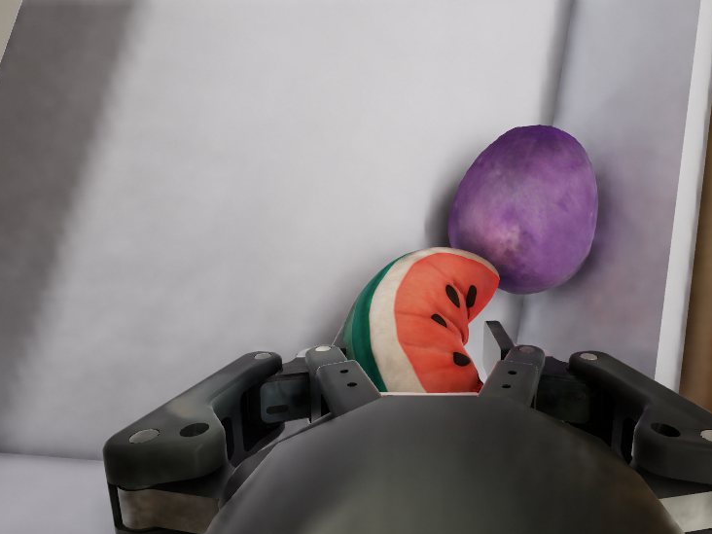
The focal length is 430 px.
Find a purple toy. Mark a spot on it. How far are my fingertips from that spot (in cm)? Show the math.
Where the fingertips would meet: at (422, 341), depth ≈ 19.4 cm
Purple toy: at (508, 201), depth ≈ 18.6 cm
Ahead = object depth - fingertip depth = 18.6 - 19.4 = -0.8 cm
Right of the fingertips ≈ 3.7 cm
Down from the fingertips ≈ -6.2 cm
Distance = sqrt(ahead^2 + right^2 + down^2) = sqrt((-0.8)^2 + 3.7^2 + (-6.2)^2) = 7.3 cm
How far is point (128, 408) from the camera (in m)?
0.182
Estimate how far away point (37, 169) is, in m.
0.176
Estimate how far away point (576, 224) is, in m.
0.189
